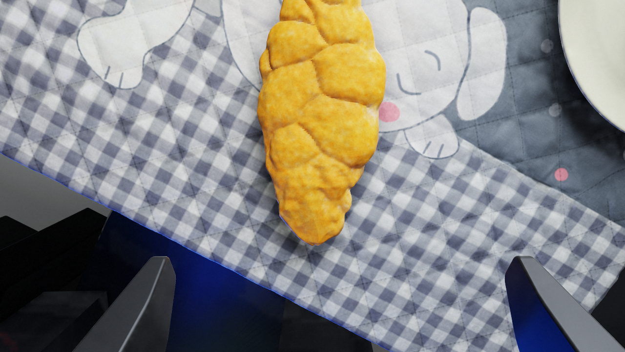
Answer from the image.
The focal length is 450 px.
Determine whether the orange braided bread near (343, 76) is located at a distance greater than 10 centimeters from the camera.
Yes
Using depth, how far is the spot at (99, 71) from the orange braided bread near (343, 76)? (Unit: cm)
Approx. 17.3 centimeters
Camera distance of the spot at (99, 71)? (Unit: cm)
Approx. 31.2 centimeters
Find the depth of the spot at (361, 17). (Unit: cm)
Approx. 27.6 centimeters
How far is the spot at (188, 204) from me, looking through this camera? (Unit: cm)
Approx. 32.9 centimeters
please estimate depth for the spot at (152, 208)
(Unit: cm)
Approx. 33.1 centimeters
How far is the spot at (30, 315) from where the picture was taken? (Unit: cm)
Approx. 79.0 centimeters
